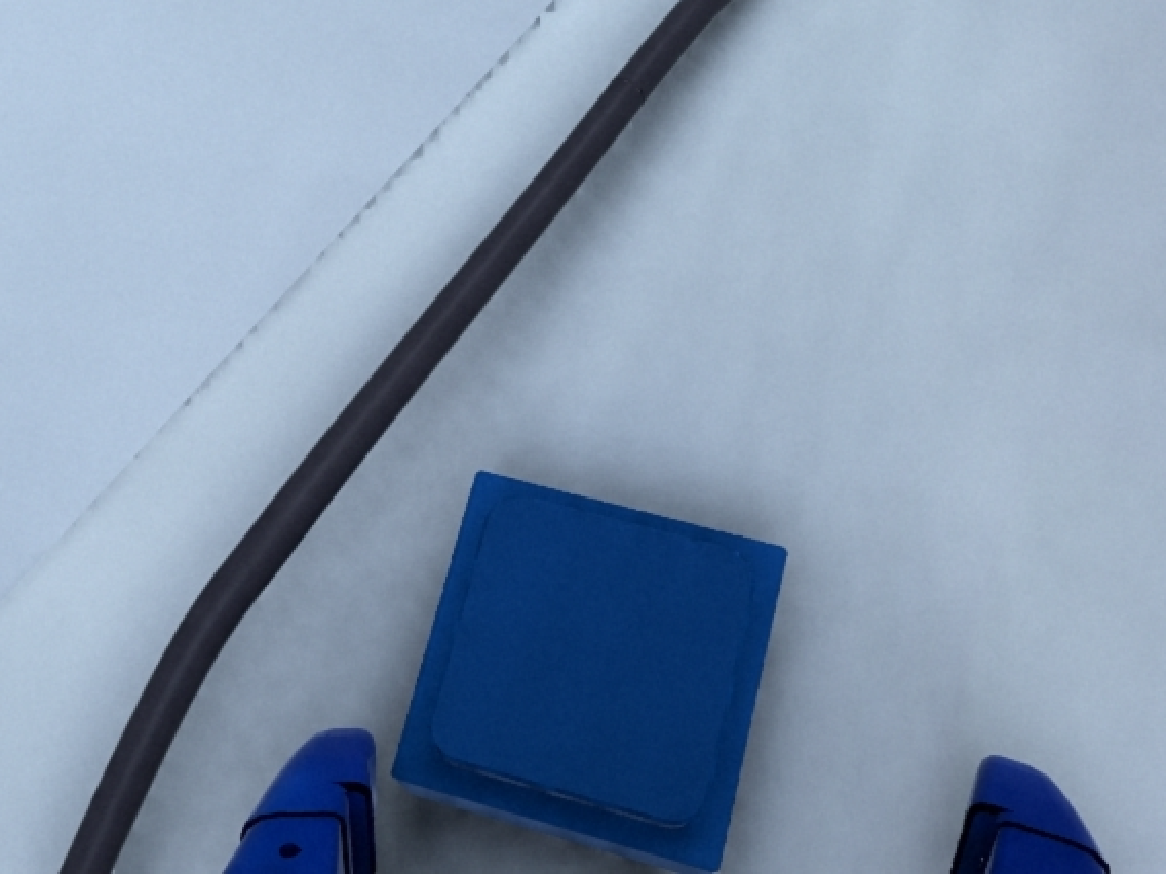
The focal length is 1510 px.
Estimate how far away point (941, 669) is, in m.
0.162
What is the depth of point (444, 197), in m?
0.186
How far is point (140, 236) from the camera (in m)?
0.188
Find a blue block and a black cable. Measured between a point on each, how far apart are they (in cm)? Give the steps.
Blue block: at (577, 714), depth ≈ 14.0 cm
Black cable: at (247, 585), depth ≈ 13.8 cm
Difference in the image plane ≈ 3.3 cm
Depth difference = 14.0 − 13.8 = 0.2 cm
Total distance = √(difference in the image plane² + depth difference²) = √(3.3² + 0.2²) = 3.3 cm
